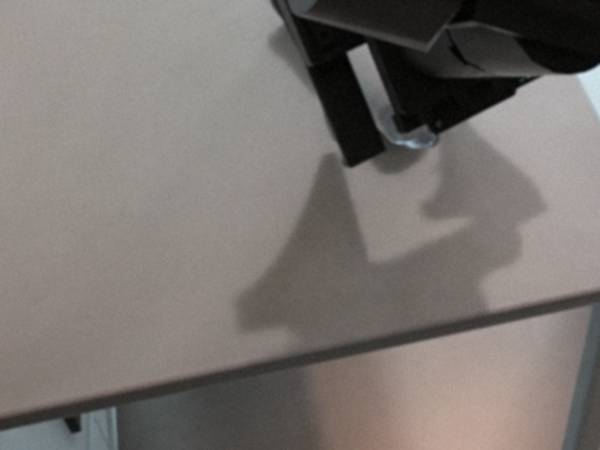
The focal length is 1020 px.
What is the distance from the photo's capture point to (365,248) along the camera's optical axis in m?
0.52

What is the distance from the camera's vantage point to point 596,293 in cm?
48.8

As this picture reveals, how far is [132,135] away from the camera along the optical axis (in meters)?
0.58

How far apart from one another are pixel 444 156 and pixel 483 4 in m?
0.21

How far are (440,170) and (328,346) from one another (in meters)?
0.12

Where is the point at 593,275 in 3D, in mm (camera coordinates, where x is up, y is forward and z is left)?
(-26, 493, -145)

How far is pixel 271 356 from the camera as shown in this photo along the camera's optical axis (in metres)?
0.48

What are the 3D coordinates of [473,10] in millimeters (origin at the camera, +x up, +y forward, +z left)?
(75, 348, -60)

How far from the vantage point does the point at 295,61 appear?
0.61 m

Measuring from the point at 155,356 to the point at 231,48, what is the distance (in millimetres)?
214

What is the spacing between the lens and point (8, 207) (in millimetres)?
554

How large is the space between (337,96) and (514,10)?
0.444ft

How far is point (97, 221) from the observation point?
542 millimetres

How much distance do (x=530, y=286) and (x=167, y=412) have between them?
920mm

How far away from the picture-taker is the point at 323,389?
4.407ft

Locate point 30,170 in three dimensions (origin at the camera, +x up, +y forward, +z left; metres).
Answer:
(0.029, 0.569, 0.141)

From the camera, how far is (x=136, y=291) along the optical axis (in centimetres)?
51.2
